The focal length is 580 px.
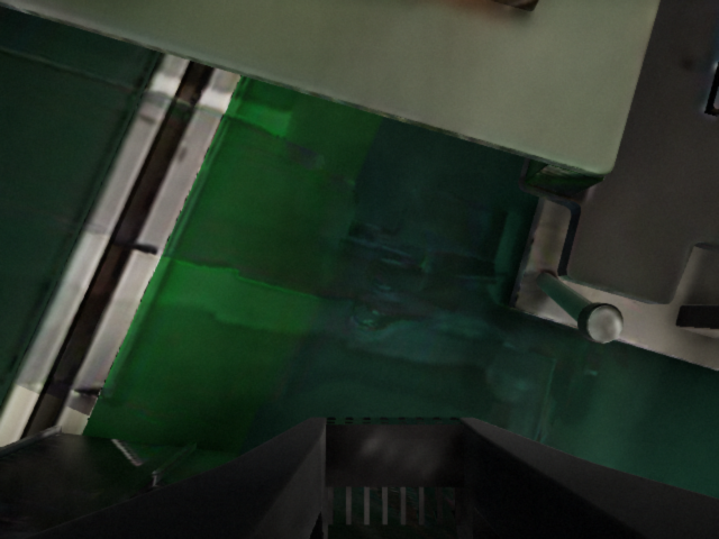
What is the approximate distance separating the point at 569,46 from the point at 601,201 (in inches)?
1.61

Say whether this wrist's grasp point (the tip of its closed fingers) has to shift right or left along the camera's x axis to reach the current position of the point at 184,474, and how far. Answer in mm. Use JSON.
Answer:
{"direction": "left", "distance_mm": 71}

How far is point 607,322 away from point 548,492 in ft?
0.378

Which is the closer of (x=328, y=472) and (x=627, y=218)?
(x=328, y=472)

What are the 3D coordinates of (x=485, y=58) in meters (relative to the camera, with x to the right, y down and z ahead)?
(0.028, -0.046, 0.127)

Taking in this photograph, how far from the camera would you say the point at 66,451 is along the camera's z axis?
9.03 inches

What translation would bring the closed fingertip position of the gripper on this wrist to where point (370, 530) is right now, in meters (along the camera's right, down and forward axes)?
(-0.001, 0.055, 0.097)

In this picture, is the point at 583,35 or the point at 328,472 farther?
the point at 583,35

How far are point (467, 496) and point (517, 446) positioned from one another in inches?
0.75

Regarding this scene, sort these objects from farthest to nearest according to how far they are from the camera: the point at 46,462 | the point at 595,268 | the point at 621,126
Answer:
the point at 46,462 > the point at 595,268 > the point at 621,126

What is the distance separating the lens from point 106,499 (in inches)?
7.33

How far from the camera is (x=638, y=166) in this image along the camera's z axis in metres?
0.148

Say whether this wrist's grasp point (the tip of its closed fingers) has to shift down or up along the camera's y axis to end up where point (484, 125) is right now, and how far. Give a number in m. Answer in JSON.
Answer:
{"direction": "up", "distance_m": 0.060}

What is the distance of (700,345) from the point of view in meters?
0.246

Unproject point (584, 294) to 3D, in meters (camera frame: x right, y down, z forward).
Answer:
(0.096, 0.011, 0.247)

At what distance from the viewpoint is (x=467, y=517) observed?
77 mm

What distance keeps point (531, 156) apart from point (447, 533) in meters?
0.129

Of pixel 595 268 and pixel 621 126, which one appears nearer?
pixel 621 126

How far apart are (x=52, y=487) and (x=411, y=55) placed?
175mm

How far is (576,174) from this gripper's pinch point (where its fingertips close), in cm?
7.8

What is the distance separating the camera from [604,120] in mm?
126

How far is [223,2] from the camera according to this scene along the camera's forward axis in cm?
12.9

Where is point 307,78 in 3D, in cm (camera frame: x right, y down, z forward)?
(-1.2, -4.2, 12.8)

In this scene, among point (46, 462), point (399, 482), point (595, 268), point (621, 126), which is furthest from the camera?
point (46, 462)

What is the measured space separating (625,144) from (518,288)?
0.108 m

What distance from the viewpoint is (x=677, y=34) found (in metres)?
0.150

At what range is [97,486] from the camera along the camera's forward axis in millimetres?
196
